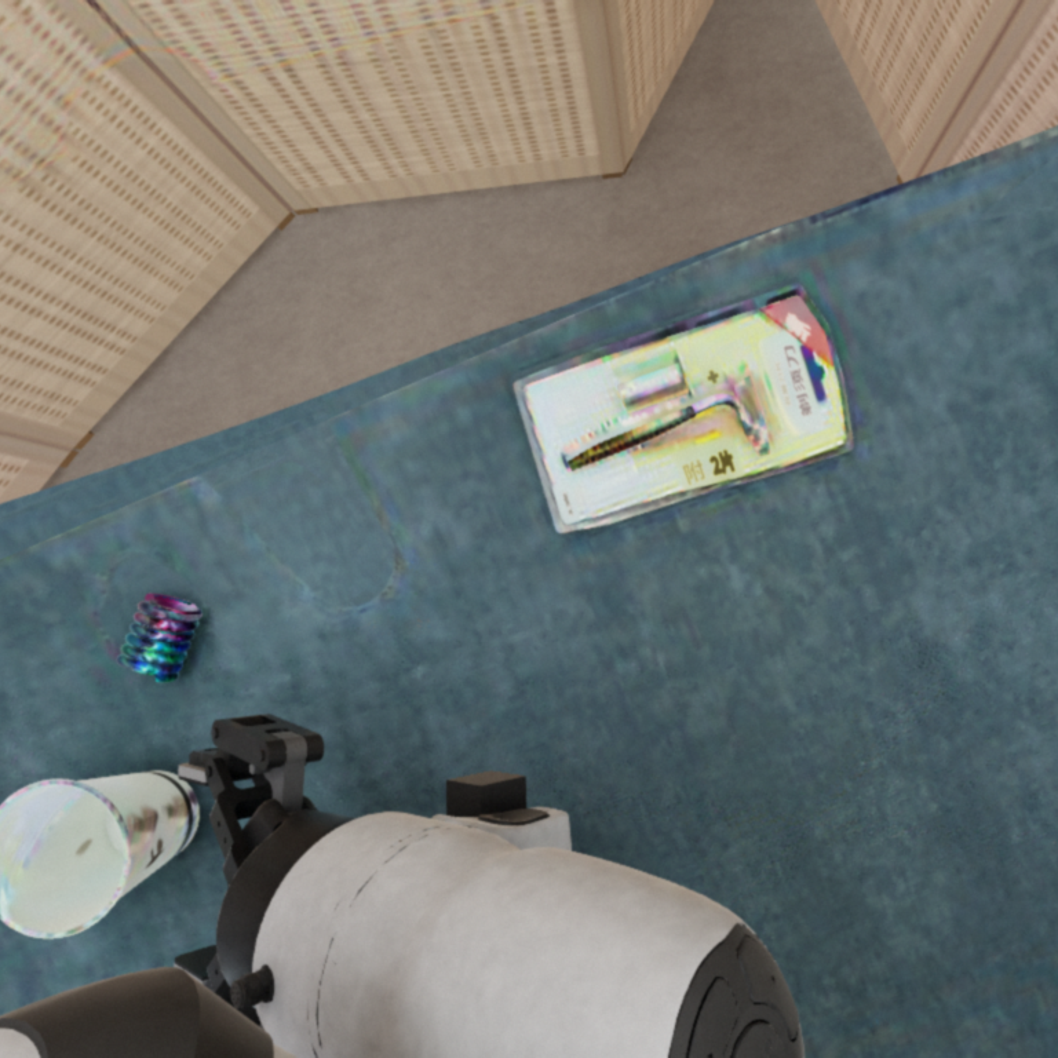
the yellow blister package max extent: 20 cm
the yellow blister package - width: 11 cm
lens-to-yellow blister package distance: 52 cm
